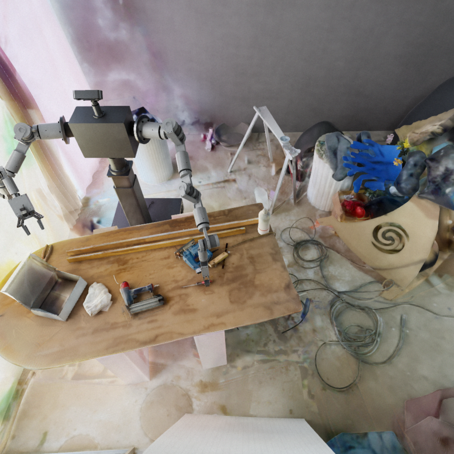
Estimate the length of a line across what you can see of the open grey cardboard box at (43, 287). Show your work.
Actual size ≈ 37.3 cm
Edge pixels: (15, 270), (74, 305)
Size in the image = sqrt((74 - 15)^2 + (305 - 270)^2) = 69 px
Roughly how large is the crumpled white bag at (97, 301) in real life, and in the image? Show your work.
Actual size ≈ 19.4 cm
Edge pixels: (92, 316), (104, 285)
Size in the image = sqrt((104 - 92)^2 + (316 - 285)^2) = 33 px
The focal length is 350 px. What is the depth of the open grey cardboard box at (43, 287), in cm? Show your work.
Distance = focal length * actual size / size in the image = 350 * 37.3 / 69 = 189.2 cm
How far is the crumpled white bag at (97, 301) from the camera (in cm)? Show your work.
Distance = focal length * actual size / size in the image = 350 * 19.4 / 33 = 205.8 cm
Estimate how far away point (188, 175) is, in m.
1.906
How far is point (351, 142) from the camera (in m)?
3.128
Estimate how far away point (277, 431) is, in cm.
200.8
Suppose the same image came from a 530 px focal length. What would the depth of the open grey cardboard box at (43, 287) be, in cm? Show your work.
Distance = focal length * actual size / size in the image = 530 * 37.3 / 69 = 286.5 cm
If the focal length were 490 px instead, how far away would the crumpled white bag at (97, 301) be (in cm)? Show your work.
Distance = focal length * actual size / size in the image = 490 * 19.4 / 33 = 288.1 cm
